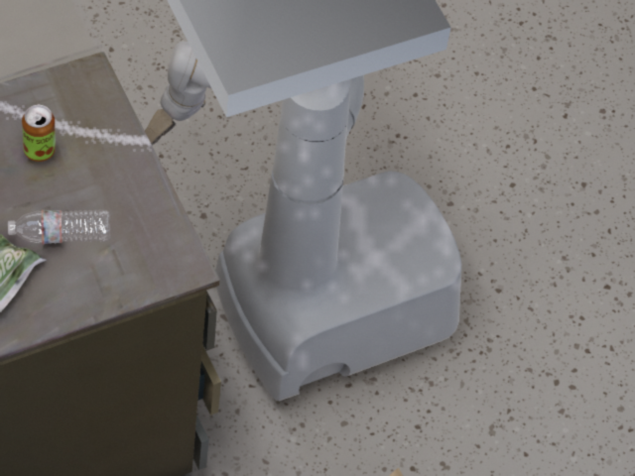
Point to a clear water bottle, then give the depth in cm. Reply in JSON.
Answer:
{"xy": [50, 232], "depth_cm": 442.1}

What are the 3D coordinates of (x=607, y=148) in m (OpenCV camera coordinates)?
(0.744, -0.230, 5.782)

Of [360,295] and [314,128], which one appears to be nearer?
[314,128]

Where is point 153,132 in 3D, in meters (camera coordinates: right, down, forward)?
(-0.361, -0.232, 4.959)

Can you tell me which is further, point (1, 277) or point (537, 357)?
point (537, 357)

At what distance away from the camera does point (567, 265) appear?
557.7 centimetres

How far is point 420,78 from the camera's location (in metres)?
5.854

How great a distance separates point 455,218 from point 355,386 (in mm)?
553

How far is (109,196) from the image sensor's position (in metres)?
4.541

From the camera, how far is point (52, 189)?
453.8cm

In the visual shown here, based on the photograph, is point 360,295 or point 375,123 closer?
point 360,295

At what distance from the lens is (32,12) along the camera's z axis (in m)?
5.866

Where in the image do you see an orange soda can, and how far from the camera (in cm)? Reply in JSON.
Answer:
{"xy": [32, 131], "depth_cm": 447.8}

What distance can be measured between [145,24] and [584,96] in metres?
1.160

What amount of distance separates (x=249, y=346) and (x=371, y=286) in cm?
33.0

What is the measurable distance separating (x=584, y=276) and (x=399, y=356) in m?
0.555

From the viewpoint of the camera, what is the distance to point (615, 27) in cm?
600.1

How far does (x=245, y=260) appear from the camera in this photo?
17.038 ft

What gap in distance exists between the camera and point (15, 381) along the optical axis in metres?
4.411
